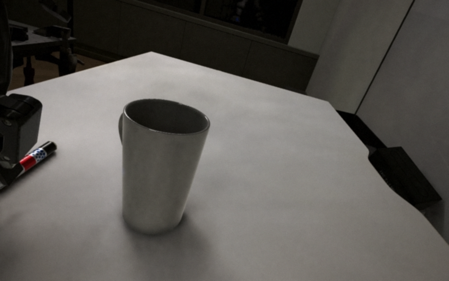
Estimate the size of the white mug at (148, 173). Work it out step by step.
True size ≈ 14.6 cm
Edges: (132, 228), (171, 100)
Size in the image = sqrt((171 - 132)^2 + (228 - 100)^2) = 134 px
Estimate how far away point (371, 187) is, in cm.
51.2
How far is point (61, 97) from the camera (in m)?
0.522
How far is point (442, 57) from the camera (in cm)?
96.2
